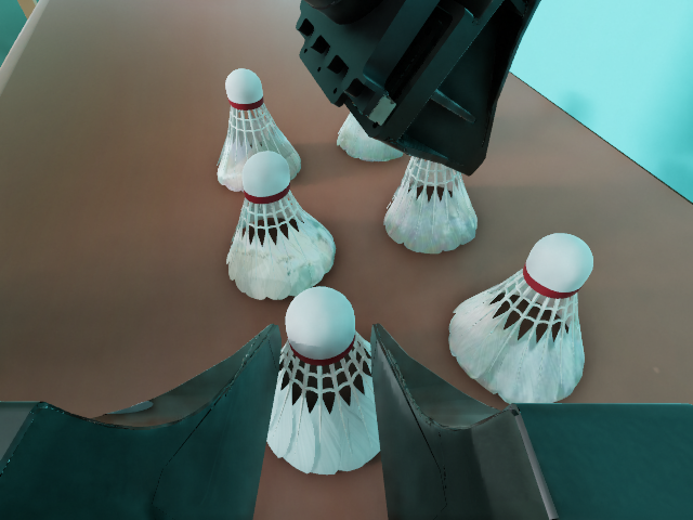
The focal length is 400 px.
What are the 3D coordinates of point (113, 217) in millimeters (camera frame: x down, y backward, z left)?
(-28, -263, 154)

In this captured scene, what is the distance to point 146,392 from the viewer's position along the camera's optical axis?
0.184 meters

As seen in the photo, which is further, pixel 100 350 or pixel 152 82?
pixel 152 82

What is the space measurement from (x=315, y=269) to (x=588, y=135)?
0.835 ft

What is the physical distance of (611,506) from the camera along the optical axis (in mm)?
30

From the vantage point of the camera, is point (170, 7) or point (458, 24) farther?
point (170, 7)

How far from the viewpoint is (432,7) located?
0.125m

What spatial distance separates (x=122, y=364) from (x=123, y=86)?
31.4cm

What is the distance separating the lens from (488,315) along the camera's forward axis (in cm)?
17.5

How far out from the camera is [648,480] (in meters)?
0.031

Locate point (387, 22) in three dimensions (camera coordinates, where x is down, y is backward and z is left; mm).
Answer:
(-75, -126, -13)

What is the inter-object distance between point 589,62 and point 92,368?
39.2 cm

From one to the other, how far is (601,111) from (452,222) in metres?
0.185

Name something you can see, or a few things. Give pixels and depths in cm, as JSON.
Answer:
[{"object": "white feather shuttlecock", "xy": [316, 322], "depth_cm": 12.3}]

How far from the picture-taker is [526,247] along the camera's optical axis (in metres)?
0.239

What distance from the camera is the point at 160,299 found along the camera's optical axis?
8.59 inches

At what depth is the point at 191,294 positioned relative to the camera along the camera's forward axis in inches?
8.68
